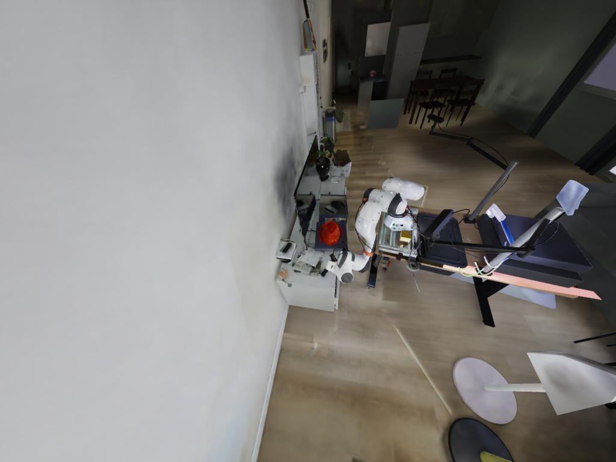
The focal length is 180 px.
> Estimate the distance between the camera and the black television located at (306, 187). Measure in metres. Round it.
About 1.39 m from the camera.
> Could you estimate how far the dark blue-grey box lid located at (324, 248) is from the camera, in metres? Round it.
Approximately 1.50 m.
> From where this photo was taken, how far away is the white pedestal furniture located at (563, 390), in metres? Round it.
I'd say 0.86 m.
> distance from the white pedestal furniture located at (563, 390) to the black television located at (306, 187), in metres? Round it.
That's roughly 1.72 m.
> From where this photo was taken, how far away is the potted plant located at (330, 141), in metres? Round it.
2.00 m.
> In this image, is pixel (418, 256) over 3 m away from the camera? Yes or no?
no
> From this vantage point, how far off is pixel (145, 346), in metres? Round it.
The camera is 0.48 m from pixel (145, 346).
